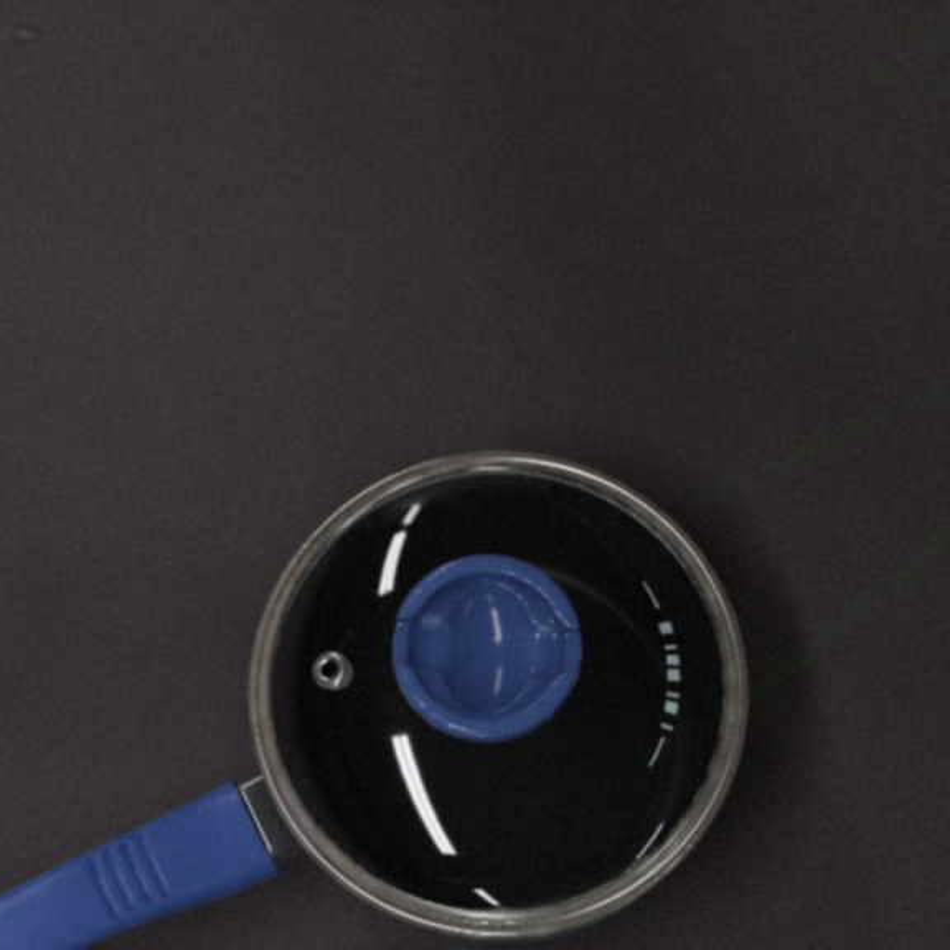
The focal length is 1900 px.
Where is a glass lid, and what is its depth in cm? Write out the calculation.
Pixel: (411, 663)
Edge pixels: (249, 694), (748, 694)
Apparent span = 748 - 249 = 499 px
Real span ~ 17.0 cm
Depth = focal length * real span / apparent span = 1900 * 17.0 / 499 = 64.7 cm
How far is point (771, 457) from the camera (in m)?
0.76
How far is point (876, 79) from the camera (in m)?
0.81
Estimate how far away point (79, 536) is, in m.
0.79
